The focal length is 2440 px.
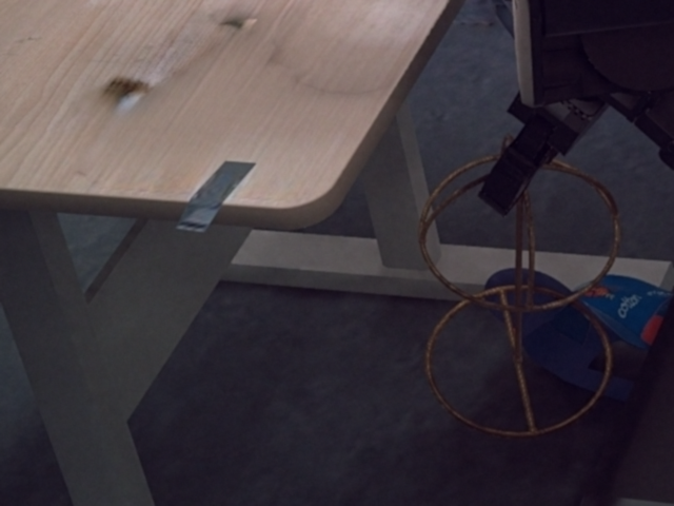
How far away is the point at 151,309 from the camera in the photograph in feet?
6.430

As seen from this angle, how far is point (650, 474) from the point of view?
1.781m

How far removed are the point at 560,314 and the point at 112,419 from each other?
583 mm

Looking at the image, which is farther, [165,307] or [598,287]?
[598,287]

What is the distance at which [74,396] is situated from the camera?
5.995 ft

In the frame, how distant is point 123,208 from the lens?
5.063 ft

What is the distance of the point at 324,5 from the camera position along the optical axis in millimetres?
1677

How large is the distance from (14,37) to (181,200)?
0.276 metres

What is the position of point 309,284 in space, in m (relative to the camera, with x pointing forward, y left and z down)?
(2.465, 0.028, 0.031)

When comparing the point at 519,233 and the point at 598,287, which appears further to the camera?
the point at 598,287

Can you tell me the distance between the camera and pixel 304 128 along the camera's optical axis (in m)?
1.558

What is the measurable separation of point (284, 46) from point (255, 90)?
0.052m

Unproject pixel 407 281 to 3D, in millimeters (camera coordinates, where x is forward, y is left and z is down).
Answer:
(2413, -69, 29)

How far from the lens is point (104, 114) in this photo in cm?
162.2

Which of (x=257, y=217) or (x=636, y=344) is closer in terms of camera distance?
(x=257, y=217)

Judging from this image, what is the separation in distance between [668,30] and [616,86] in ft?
0.147

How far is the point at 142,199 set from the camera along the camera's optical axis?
1532mm
